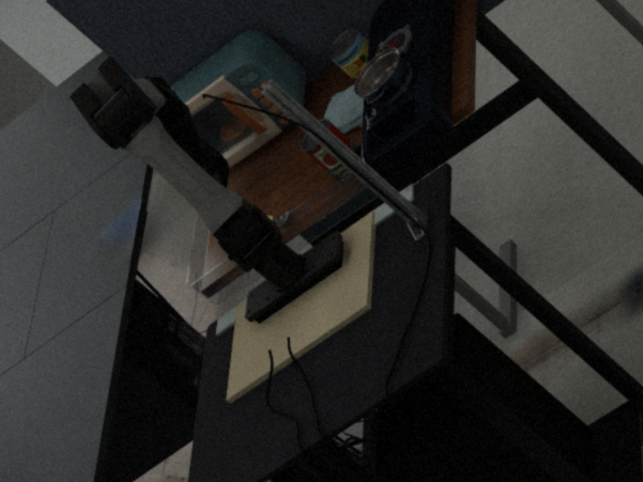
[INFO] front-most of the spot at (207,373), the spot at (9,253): The spot at (207,373)
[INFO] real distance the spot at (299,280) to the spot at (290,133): 1.6 feet
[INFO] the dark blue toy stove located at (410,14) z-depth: 15.7 feet
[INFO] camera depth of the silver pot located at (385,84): 15.1 feet
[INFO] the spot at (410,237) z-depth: 14.4 feet
